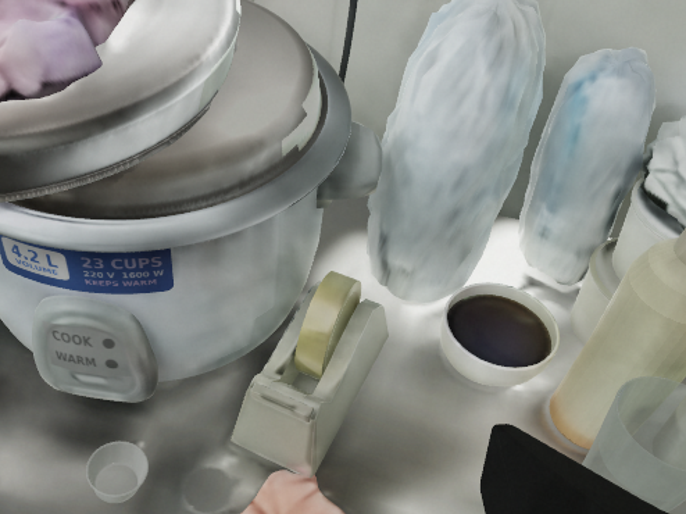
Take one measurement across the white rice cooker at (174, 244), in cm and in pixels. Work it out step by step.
Actual size ≈ 35.6 cm
Opposite edges: (5, 323), (381, 150)
Size in pixels = √((381 − 5)² + (323 − 150)²) = 414 px
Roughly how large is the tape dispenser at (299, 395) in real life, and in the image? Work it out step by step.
Actual size ≈ 17.8 cm
Opposite edges: (266, 458), (361, 282)
Size in pixels = √((361 − 266)² + (458 − 282)²) = 200 px
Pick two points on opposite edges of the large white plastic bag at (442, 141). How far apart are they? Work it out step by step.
Actual size ≈ 12.5 cm
Opposite edges: (387, 123), (519, 166)
Size in pixels = √((519 − 387)² + (166 − 123)²) = 139 px
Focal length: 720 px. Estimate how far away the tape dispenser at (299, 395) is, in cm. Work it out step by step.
Distance = focal length × actual size ÷ size in pixels = 720 × 17.8 ÷ 200 = 64.1 cm
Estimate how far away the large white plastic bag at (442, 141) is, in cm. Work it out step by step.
Distance = focal length × actual size ÷ size in pixels = 720 × 12.5 ÷ 139 = 64.7 cm
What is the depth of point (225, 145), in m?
0.517
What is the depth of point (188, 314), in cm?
58.2
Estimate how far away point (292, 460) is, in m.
0.622
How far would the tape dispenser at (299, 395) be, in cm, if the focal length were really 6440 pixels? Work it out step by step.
Distance = focal length × actual size ÷ size in pixels = 6440 × 17.8 ÷ 200 = 573.2 cm
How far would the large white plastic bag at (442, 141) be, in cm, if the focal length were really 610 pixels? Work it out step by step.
Distance = focal length × actual size ÷ size in pixels = 610 × 12.5 ÷ 139 = 54.9 cm
